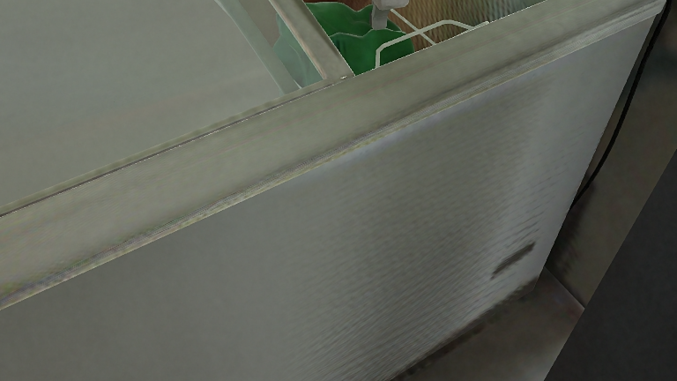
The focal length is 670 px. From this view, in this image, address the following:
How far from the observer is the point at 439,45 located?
707 mm

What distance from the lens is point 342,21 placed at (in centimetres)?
91.3

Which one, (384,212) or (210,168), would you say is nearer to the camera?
(210,168)

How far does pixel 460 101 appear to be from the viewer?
2.377 ft

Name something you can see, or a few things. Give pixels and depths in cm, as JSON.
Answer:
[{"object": "black cord", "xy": [636, 81], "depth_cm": 96.6}]

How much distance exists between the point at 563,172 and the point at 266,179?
58.5cm

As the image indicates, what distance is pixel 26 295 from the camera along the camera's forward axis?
54.1 cm

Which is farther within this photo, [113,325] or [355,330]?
[355,330]

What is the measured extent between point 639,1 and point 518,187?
29.4cm

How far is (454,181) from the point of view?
0.844 meters

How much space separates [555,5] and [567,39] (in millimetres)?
41

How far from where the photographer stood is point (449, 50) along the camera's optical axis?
707 millimetres

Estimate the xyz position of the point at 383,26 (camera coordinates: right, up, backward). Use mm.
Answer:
(54, 197, -803)

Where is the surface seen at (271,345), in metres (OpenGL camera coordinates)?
(-0.085, -0.197, -0.850)

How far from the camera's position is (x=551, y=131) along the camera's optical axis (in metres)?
0.912

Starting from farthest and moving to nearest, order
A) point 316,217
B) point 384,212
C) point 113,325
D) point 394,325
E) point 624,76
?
point 394,325
point 624,76
point 384,212
point 316,217
point 113,325

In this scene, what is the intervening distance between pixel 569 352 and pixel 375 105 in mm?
353

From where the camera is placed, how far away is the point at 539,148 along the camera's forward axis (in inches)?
36.40
